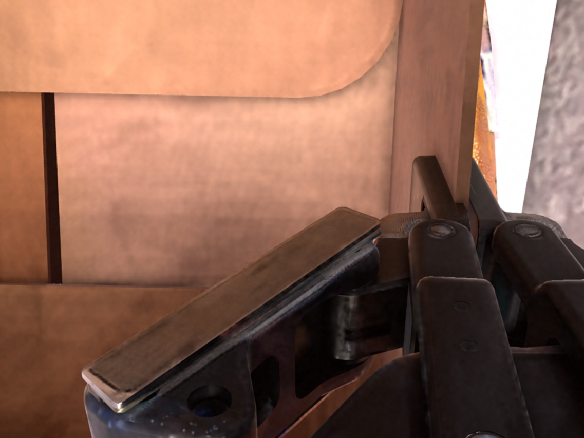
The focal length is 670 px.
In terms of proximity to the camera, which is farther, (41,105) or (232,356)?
(41,105)

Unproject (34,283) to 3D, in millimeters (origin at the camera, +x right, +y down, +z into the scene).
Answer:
(-97, 24, 253)

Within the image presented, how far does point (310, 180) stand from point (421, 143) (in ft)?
0.233

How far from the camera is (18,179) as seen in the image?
24.9 cm

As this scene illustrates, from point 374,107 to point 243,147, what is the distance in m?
0.050

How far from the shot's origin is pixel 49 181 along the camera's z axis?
0.948ft

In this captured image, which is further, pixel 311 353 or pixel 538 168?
pixel 538 168

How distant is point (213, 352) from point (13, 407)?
0.648 ft

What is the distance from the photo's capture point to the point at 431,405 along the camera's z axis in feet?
0.267

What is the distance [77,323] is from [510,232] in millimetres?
181

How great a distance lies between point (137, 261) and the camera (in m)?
0.254

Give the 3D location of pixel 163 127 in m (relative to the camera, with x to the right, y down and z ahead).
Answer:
(-0.047, -0.034, 0.245)

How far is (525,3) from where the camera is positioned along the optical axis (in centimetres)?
39.3

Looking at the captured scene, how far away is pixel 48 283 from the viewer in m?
0.256

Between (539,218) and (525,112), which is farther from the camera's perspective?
(525,112)

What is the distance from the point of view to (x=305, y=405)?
120 millimetres

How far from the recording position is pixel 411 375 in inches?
3.70

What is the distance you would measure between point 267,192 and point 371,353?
5.11 inches

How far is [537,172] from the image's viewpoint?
0.428 m

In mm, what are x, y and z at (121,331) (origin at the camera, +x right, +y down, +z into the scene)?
(-64, 43, 253)

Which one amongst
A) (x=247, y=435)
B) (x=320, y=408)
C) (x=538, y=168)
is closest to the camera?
(x=247, y=435)

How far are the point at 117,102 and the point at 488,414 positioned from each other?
19.8 cm

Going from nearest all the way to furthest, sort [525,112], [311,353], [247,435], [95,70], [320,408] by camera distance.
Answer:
[247,435] → [311,353] → [95,70] → [320,408] → [525,112]
